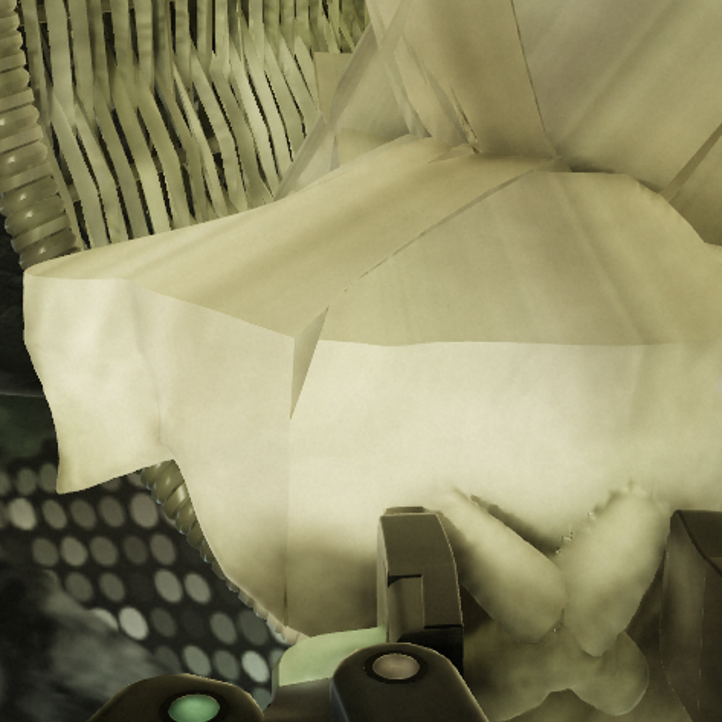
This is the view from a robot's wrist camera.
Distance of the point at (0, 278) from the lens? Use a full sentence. From the viewpoint of this photo, the point at (0, 278) is 51.1 cm away.
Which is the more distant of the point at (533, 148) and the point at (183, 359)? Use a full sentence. In terms of distance to the camera, between the point at (533, 148) and the point at (183, 359) the larger belongs to the point at (533, 148).
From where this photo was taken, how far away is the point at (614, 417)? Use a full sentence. The distance between the camera and the point at (614, 417) comes out to 16.7 cm.
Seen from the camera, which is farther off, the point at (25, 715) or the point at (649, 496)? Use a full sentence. Of the point at (25, 715) and the point at (649, 496), the one farther from the camera is the point at (25, 715).
